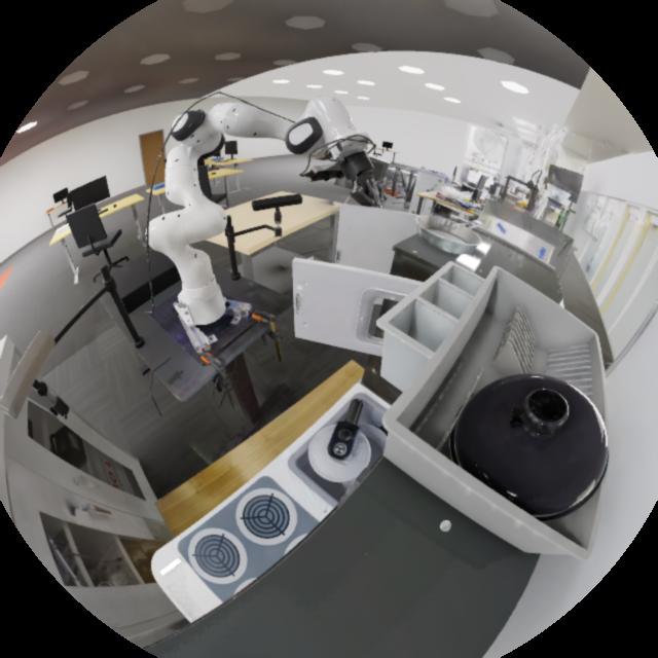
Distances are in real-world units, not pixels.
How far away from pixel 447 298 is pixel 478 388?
0.259 ft

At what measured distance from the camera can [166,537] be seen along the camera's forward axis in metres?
0.700

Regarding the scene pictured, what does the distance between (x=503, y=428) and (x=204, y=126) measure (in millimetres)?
915

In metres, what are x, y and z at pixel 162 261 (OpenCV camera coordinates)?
(-0.861, -0.349, 1.100)

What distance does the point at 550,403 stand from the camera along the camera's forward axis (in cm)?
10.6

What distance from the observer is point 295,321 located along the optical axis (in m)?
0.411

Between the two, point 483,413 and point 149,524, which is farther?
point 149,524

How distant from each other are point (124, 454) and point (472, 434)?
1559 millimetres

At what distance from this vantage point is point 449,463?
0.294ft

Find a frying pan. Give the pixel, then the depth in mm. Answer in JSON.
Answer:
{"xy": [444, 240], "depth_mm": 349}

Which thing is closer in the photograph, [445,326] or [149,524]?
[445,326]

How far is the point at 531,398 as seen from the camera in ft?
0.378

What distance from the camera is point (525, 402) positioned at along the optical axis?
11.5 centimetres

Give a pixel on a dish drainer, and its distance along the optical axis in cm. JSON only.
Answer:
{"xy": [485, 332], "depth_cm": 23.1}

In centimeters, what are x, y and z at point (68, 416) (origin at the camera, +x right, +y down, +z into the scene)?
(-104.5, 35.2, 59.4)

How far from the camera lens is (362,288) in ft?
1.110

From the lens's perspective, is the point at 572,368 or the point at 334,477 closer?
the point at 572,368

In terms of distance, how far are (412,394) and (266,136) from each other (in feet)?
2.626

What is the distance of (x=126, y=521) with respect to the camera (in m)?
0.534
